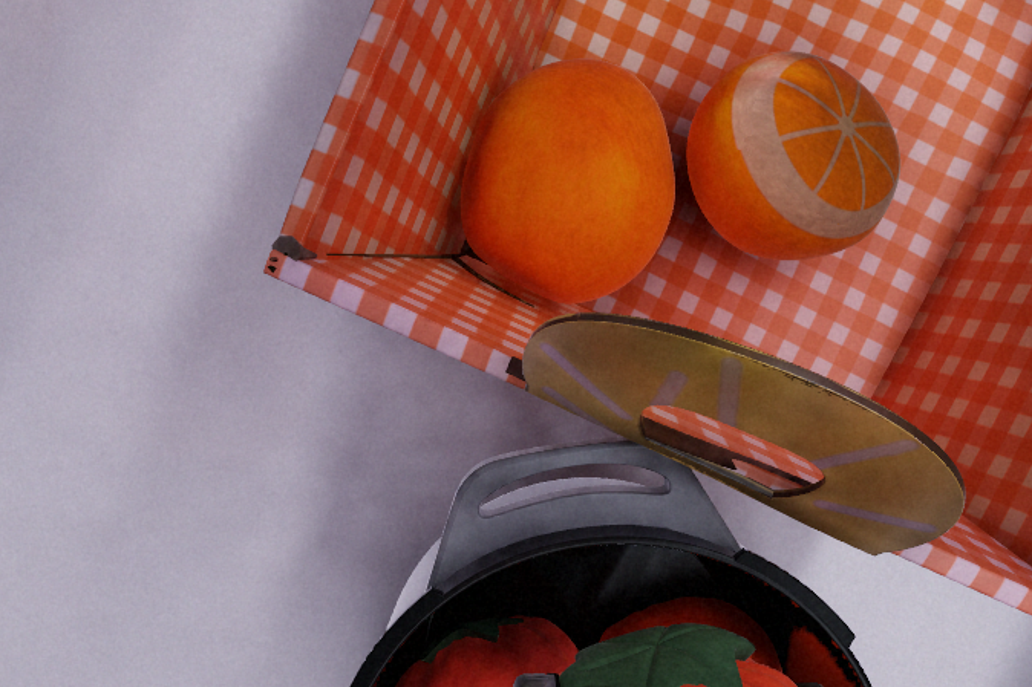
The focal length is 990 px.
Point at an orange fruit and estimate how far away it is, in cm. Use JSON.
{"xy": [594, 153], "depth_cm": 22.0}
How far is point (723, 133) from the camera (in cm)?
22.2
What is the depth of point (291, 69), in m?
0.27
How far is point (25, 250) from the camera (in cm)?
27.2
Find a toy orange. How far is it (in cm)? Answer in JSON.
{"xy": [770, 175], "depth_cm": 22.0}
